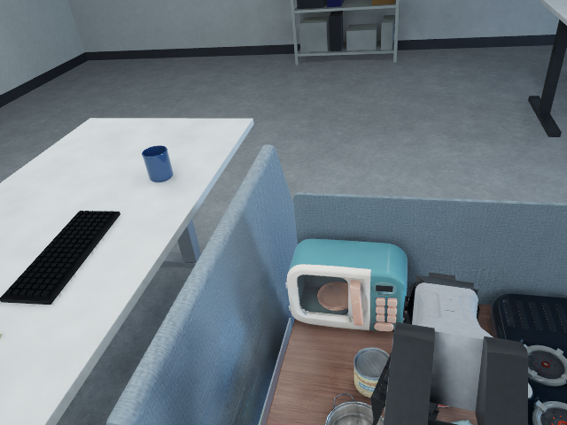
Input: Camera-to-black keyboard seen at (x=53, y=279) range?
Output: about 42.7 inches
Input: What is the true 3D distance from the mug seen at (x=154, y=158) to the black keyboard seen at (x=53, y=279)?
Output: about 19.0 inches
Input: Estimate how far from the lens the mug seen at (x=154, y=158) is.
Output: about 55.3 inches
Input: What's the range from the camera to pixel (x=62, y=166)?
Output: about 64.1 inches
Input: What distance separates pixel (x=127, y=287) from the camera?
Output: about 41.7 inches
Input: Where along the depth axis is pixel (x=174, y=226), counting from the camera?
Output: about 49.1 inches
